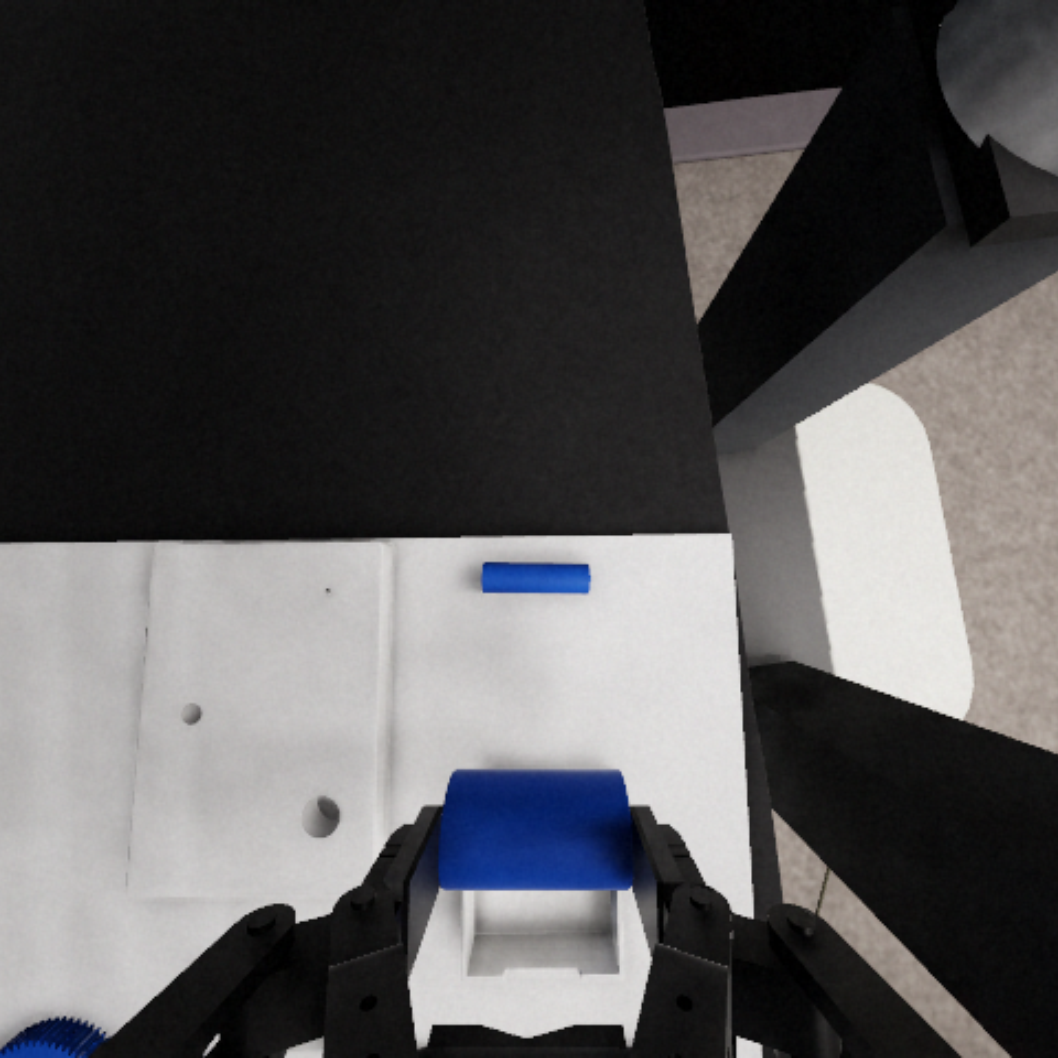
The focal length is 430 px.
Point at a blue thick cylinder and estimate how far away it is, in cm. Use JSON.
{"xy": [558, 840], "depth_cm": 12.6}
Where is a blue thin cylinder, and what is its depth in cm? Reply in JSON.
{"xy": [525, 571], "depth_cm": 19.4}
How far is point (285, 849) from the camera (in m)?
0.182
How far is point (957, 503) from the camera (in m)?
1.038
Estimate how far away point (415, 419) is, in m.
0.222
